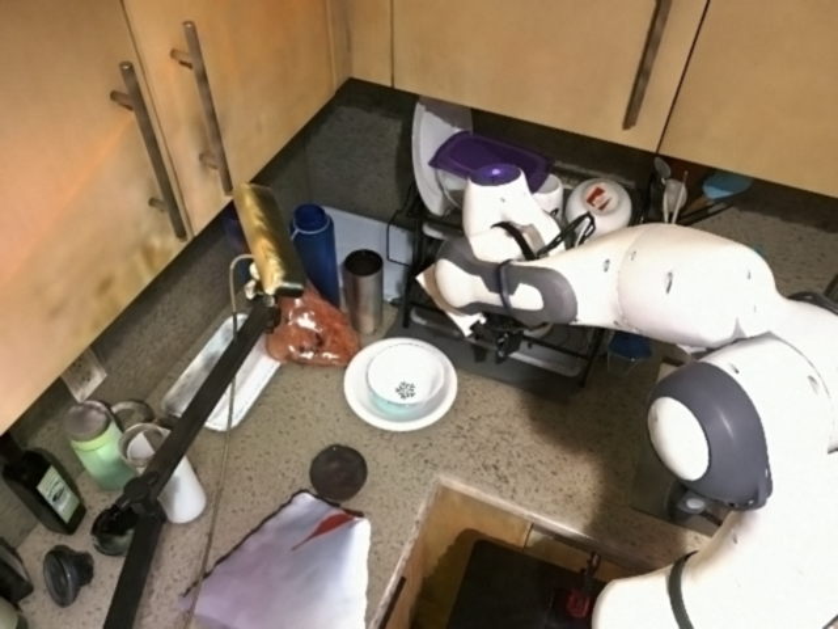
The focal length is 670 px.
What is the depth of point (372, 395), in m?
1.372
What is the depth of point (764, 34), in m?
0.810
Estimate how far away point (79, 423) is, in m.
1.113
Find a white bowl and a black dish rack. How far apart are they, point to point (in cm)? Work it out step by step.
White bowl: pixel (403, 379), depth ≈ 139.2 cm
Black dish rack: pixel (415, 206), depth ≈ 126.7 cm
Offset in the image plane ≈ 33.8 cm
Depth offset = 139.2 - 126.7 = 12.5 cm
Distance = √(offset in the image plane² + depth offset²) = √(33.8² + 12.5²) = 36.0 cm
